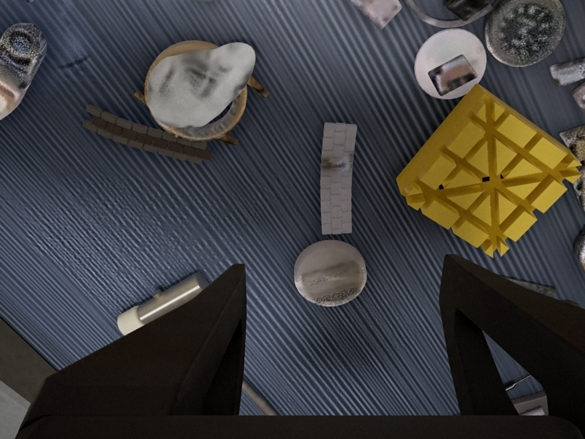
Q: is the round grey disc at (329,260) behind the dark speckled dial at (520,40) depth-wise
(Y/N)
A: Y
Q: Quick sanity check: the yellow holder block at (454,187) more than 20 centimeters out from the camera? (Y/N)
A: Y
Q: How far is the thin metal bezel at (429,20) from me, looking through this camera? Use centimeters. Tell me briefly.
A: Estimated at 23.3 centimeters.
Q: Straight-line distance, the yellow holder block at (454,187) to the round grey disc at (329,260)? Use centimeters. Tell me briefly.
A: Approximately 6.2 centimeters.
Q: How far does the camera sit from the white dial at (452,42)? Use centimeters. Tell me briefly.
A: It's roughly 24.0 centimeters from the lens.
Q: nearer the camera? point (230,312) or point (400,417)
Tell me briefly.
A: Point (400,417) is in front.
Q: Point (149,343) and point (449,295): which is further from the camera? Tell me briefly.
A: Point (449,295).
